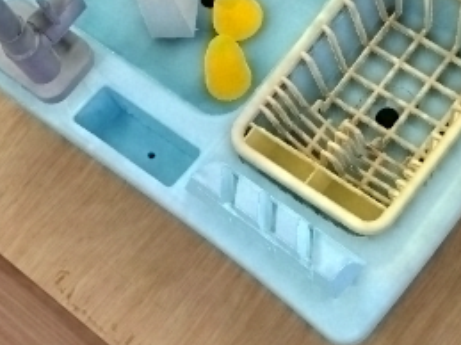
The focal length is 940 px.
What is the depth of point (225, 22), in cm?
71.4
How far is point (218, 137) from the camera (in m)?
0.65
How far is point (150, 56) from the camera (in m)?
0.74
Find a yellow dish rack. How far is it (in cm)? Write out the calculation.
Pixel: (258, 146)
Edge pixels: (306, 30), (454, 142)
Apparent size = √((454 - 306)² + (142 - 30)²) = 186 px
Actual size ≈ 13.0 cm
Distance from the camera = focal length · actual size / apparent size = 940 · 13.0 / 186 = 65.7 cm
